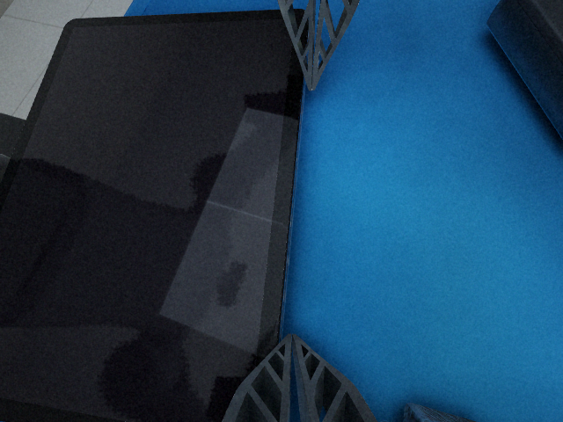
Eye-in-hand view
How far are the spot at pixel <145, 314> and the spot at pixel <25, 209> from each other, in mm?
Straight line: 93 millimetres.
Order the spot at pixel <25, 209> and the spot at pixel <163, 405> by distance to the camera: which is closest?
The spot at pixel <163, 405> is closest.
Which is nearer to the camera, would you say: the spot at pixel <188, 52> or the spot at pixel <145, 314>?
The spot at pixel <145, 314> is nearer the lens.
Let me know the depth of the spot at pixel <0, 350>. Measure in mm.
It's 129 millimetres away.
